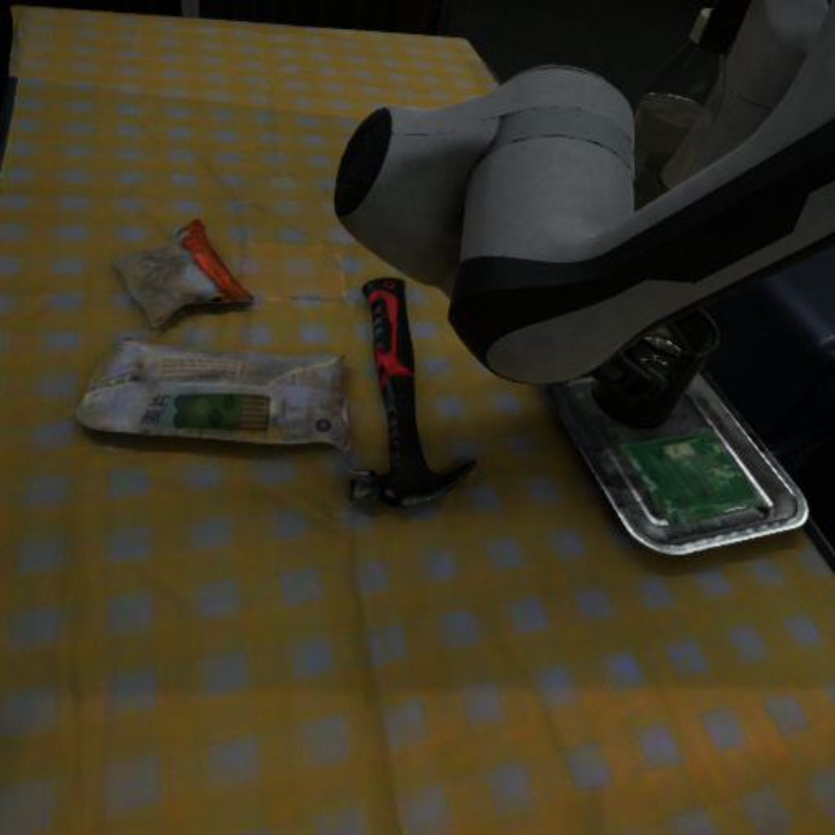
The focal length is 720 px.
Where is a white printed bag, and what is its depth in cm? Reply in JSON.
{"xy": [172, 385], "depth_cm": 58.4}
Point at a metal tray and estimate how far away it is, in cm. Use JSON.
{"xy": [746, 524], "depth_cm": 62.8}
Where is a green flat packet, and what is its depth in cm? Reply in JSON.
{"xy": [702, 465], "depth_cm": 65.9}
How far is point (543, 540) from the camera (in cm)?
58.2
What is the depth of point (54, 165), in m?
0.809
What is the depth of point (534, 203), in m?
0.368
